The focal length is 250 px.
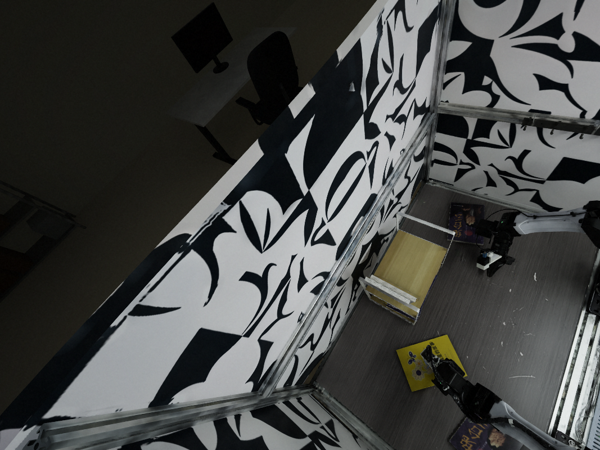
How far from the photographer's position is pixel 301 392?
0.976 meters

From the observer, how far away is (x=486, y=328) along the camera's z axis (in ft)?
3.008

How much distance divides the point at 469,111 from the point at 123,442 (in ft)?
4.147

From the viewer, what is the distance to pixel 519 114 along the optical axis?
0.814 meters

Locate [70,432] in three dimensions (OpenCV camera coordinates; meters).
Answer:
(-0.268, 0.247, 0.321)

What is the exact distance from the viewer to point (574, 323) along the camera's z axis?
2.719 ft

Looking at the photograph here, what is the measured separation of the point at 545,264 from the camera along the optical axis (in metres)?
0.941

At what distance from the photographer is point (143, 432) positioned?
1.342ft

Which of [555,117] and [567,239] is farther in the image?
[567,239]

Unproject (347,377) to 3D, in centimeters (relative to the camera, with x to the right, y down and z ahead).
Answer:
(20.7, 62.5, 101.0)

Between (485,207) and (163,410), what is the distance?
1.377 meters

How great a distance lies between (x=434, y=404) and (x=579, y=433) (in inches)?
16.01

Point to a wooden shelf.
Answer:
(407, 264)

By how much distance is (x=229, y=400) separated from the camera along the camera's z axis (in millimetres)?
607

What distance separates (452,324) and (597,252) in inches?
24.96

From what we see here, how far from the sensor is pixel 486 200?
3.798ft

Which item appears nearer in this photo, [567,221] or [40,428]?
[40,428]
